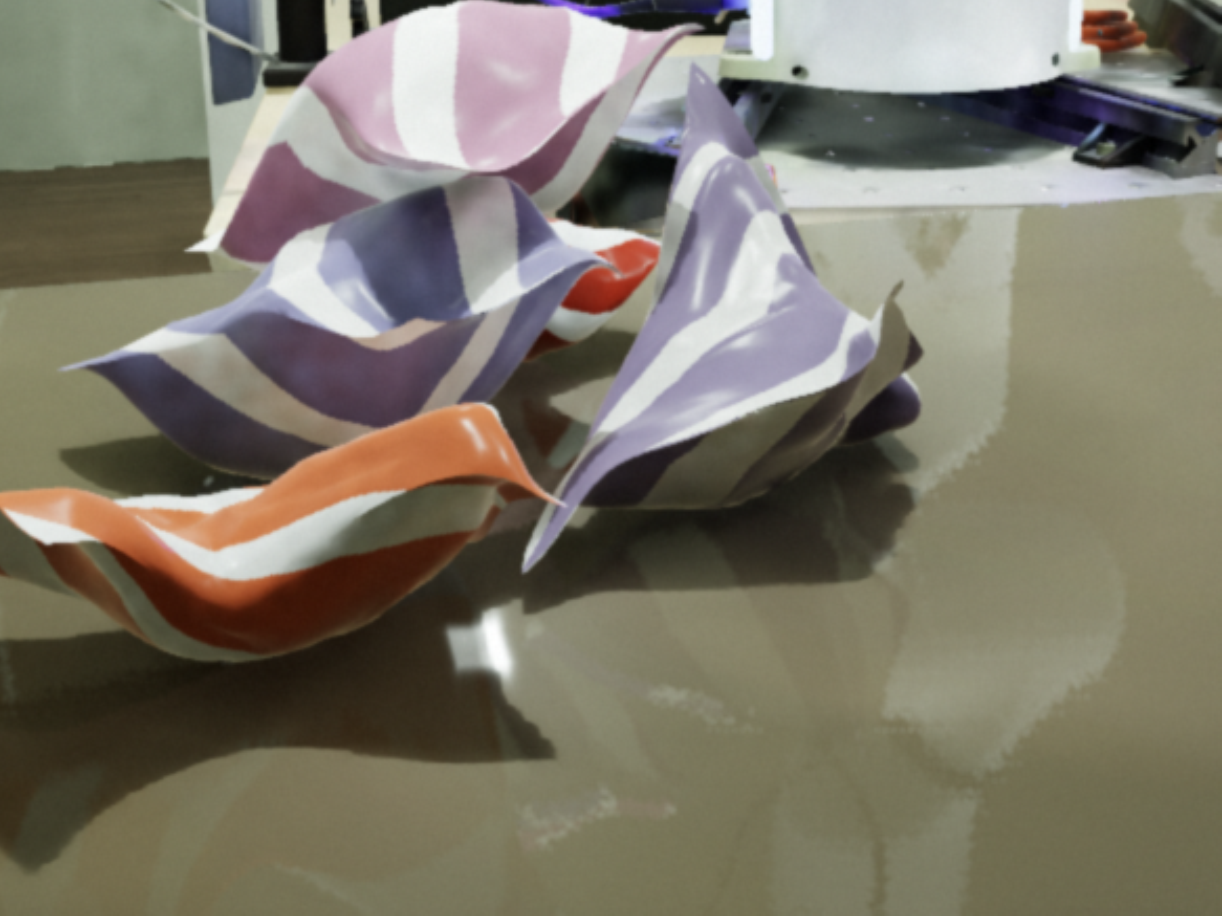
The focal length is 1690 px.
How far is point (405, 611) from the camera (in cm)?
26.7
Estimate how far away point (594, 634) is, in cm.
25.8
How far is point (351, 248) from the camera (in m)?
0.285
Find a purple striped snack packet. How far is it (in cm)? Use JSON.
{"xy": [740, 344], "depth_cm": 29.3}
